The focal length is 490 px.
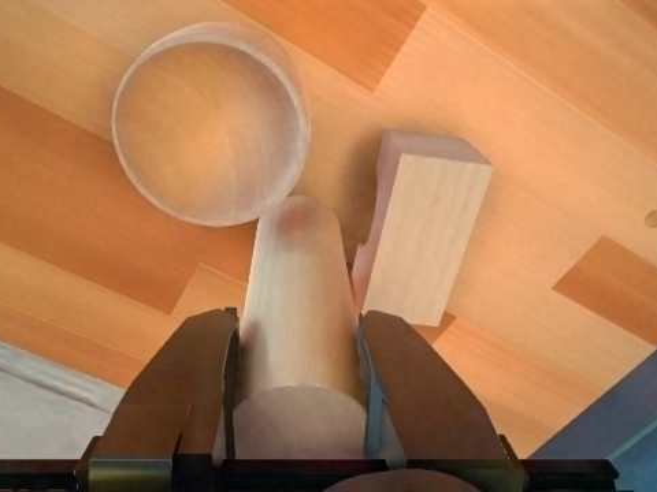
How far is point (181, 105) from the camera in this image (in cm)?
12.8

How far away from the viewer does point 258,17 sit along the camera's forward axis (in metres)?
0.154

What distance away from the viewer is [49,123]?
0.165m

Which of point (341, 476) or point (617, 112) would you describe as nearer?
point (341, 476)

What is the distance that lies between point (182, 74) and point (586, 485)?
11.8cm

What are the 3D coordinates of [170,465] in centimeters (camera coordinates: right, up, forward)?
(-2.2, -3.0, 6.6)

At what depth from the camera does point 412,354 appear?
95 mm

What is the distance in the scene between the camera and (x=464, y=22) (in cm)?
15.9

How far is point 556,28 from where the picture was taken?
16.2cm

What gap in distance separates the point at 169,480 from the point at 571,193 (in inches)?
6.89

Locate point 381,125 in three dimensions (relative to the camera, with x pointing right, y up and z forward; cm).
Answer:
(1.8, 4.2, 17.3)

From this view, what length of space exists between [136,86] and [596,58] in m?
0.145

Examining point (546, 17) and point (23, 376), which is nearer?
point (546, 17)

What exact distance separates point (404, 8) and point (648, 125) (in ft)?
0.314

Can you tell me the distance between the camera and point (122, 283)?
0.647 ft

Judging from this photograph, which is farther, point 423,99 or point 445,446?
point 423,99

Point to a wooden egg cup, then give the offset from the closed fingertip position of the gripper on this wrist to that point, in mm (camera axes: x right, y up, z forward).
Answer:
(182, 149), offset (-32, 53, 14)

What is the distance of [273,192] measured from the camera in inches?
4.96

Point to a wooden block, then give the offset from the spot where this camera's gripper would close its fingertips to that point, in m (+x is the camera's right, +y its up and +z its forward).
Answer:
[416, 265], offset (0.036, 0.020, 0.049)
